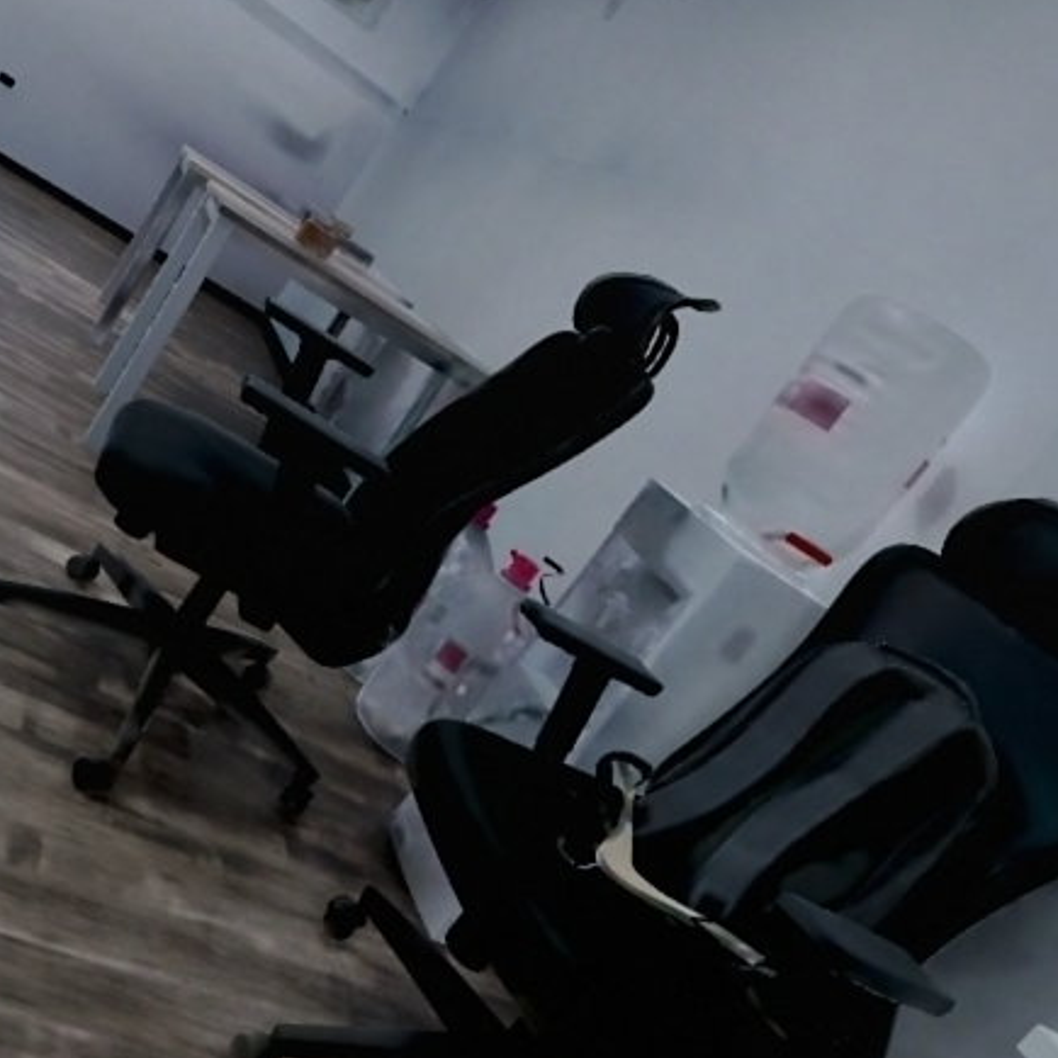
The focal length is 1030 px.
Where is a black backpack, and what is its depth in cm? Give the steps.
Location: (845, 777)
Opposite edges: (738, 712), (900, 902)
Size in the image = sqrt((900 - 738)^2 + (902 - 712)^2) = 250 px
Physical size: about 32.6 cm
Depth = focal length * physical size / size in the image = 1030 * 32.6 / 250 = 134.3 cm
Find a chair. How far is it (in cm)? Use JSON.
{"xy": [390, 533], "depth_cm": 179.7}
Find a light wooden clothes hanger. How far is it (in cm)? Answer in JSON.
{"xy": [614, 852], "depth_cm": 128.6}
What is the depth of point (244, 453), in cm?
190.9
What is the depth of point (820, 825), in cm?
125.3
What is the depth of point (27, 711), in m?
1.613
